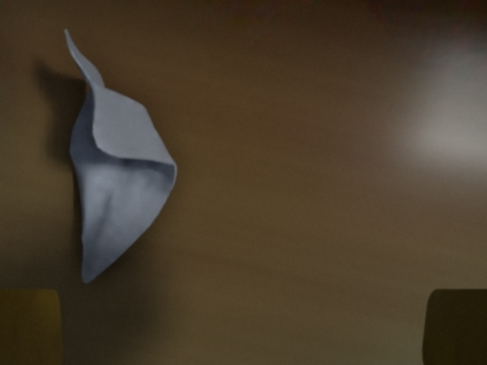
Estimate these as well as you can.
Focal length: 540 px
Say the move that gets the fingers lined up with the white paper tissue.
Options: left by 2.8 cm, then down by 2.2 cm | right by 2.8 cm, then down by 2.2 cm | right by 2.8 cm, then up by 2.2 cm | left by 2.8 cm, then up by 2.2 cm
left by 2.8 cm, then up by 2.2 cm
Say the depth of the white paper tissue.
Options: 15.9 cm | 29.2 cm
15.9 cm
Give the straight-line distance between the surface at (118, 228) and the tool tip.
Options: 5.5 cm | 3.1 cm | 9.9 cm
9.9 cm
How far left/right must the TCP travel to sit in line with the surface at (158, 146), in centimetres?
left by 2.0 cm
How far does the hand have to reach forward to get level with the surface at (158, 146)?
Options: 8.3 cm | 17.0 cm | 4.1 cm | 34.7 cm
8.3 cm
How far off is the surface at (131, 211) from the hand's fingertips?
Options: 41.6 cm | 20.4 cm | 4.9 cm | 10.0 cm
10.0 cm
